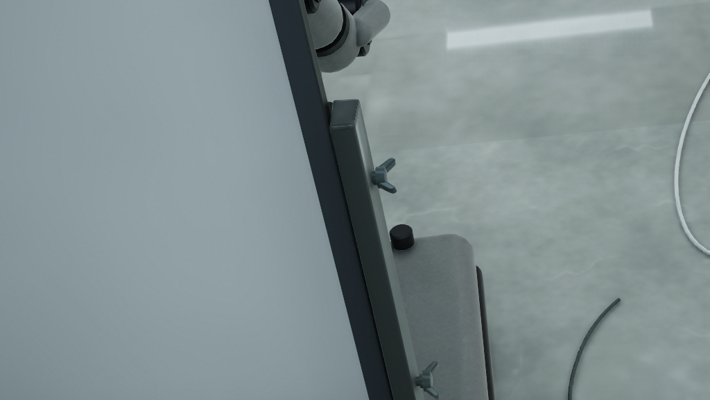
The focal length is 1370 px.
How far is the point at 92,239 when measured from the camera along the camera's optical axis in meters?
1.032

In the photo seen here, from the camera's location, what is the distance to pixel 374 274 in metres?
1.015

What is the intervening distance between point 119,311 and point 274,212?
166 millimetres

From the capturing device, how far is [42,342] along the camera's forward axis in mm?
1104

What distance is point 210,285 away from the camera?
3.450 feet

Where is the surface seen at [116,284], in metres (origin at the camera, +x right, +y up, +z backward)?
(-0.184, -0.065, -1.058)

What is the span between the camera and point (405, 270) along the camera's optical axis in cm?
230.3

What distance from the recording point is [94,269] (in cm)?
105.1

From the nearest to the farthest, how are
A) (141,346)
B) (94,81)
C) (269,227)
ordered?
(94,81) → (269,227) → (141,346)

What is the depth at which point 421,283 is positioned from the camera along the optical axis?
226.9 centimetres

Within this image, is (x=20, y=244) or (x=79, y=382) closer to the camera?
(x=20, y=244)

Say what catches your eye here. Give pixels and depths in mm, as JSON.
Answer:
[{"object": "white power cord", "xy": [678, 203], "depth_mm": 2592}, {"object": "dark metal board stand", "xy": [344, 114], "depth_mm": 946}]

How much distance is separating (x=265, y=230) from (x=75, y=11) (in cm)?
21.6

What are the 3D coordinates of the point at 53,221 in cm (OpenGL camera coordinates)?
(-22.5, -1.6, -102.4)

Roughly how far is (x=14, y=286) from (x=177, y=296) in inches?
5.06

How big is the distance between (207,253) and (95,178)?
0.102 meters

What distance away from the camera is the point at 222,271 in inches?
40.99

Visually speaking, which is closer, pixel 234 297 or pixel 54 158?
pixel 54 158
